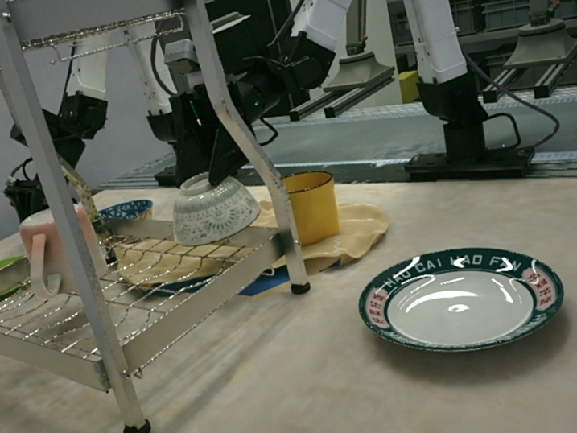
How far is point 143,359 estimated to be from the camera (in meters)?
0.553

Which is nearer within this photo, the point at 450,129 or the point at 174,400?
the point at 174,400

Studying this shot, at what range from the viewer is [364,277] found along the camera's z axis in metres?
0.723

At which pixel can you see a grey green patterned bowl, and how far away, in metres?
(229, 211), 0.722 metres

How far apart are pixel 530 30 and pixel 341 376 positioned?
1258 mm

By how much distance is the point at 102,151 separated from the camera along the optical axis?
59.57 inches

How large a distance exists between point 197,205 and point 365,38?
125.0cm

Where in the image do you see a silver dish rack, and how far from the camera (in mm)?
(11,26), 419 mm

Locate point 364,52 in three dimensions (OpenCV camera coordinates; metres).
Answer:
(0.233, -0.499, 1.834)

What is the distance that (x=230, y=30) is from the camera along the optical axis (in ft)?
2.588

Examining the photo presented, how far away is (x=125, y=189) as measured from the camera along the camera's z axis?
139.5 centimetres

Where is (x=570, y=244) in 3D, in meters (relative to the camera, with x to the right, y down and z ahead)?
(0.324, 0.032, 0.685)

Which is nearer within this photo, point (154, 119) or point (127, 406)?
point (127, 406)

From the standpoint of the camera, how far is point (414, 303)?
627 millimetres

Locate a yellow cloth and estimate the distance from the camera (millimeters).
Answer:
(355,233), 819 millimeters

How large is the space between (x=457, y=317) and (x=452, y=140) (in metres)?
0.436

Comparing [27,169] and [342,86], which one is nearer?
[27,169]

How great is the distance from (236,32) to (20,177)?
77.1 centimetres

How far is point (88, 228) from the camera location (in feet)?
2.482

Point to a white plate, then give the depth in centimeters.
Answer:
(448,298), 62.2 centimeters

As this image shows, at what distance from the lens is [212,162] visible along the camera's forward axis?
0.726 metres
